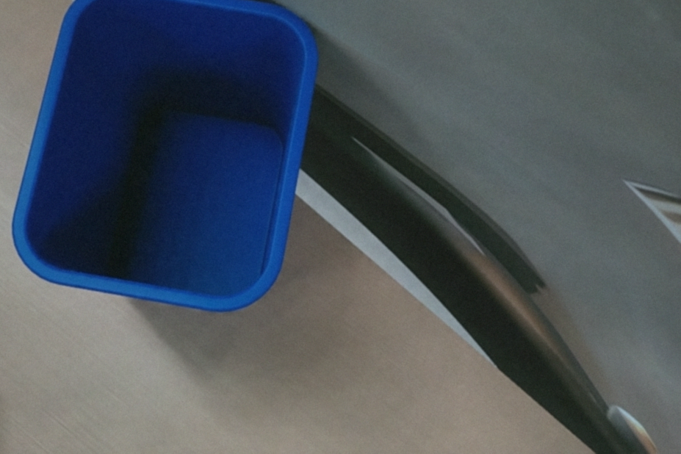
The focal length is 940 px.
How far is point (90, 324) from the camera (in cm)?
90.3
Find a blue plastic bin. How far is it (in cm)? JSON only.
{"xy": [139, 113], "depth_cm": 93.4}
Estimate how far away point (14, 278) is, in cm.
91.2
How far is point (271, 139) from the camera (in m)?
0.95
